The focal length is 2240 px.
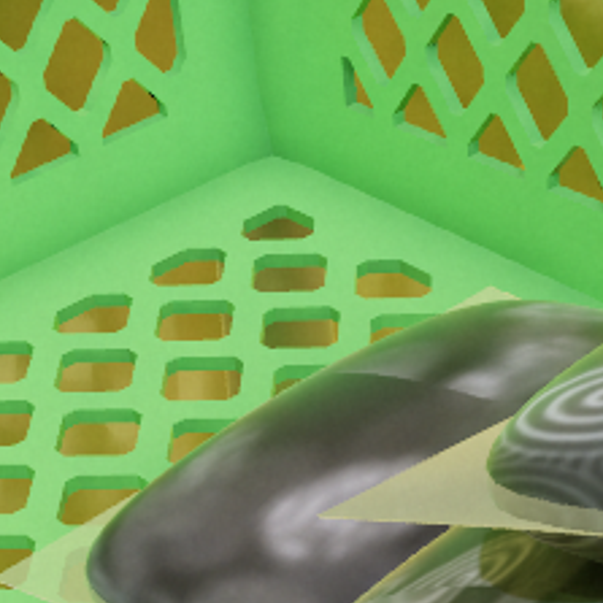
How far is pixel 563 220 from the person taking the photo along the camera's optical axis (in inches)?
16.38

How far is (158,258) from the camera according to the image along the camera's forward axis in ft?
1.454

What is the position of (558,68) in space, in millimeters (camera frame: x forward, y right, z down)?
(408, 46, -42)

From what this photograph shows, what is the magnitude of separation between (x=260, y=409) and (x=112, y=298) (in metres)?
0.083

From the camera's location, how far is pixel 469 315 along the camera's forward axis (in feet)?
1.224

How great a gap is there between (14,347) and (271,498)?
108 millimetres

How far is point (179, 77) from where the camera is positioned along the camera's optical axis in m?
0.462

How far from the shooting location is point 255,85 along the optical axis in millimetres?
473

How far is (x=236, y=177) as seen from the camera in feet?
1.541

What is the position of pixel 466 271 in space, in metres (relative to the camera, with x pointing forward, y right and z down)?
(0.427, 0.031, -0.006)

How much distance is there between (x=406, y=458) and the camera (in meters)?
0.325

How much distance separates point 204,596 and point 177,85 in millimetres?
166

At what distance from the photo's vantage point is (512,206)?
42.6 cm

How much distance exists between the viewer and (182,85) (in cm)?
46.3

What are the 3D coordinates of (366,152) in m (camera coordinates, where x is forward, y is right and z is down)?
(0.455, 0.013, -0.030)
